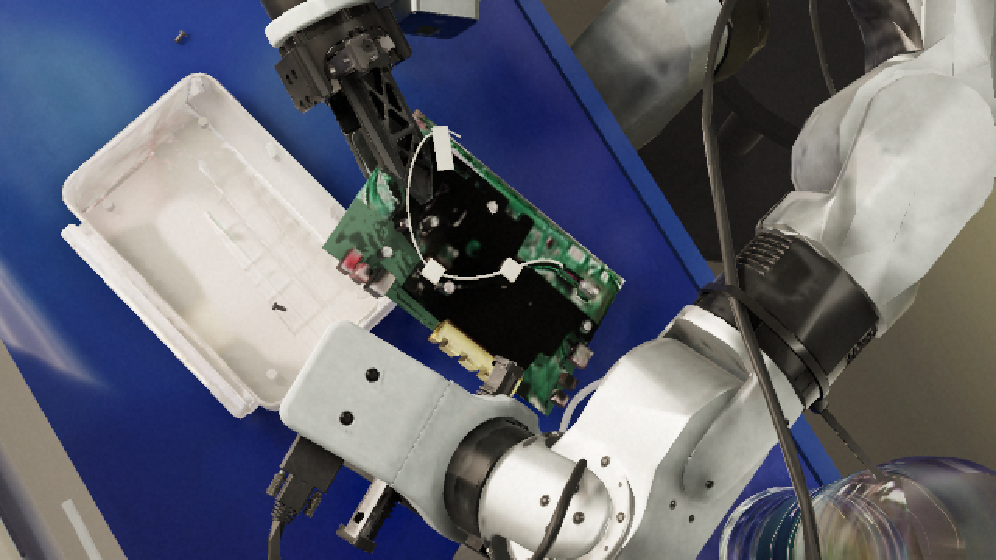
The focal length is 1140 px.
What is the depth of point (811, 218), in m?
0.425
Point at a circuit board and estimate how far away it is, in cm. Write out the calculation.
Location: (548, 321)
Opposite edges: (367, 179), (592, 352)
Apparent size = sqrt((592 - 367)^2 + (352 - 179)^2) = 284 px
Real size ≈ 16.4 cm
Depth = focal length * real size / apparent size = 1140 * 16.4 / 284 = 65.8 cm
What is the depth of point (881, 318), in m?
0.427
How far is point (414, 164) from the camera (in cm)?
61.0
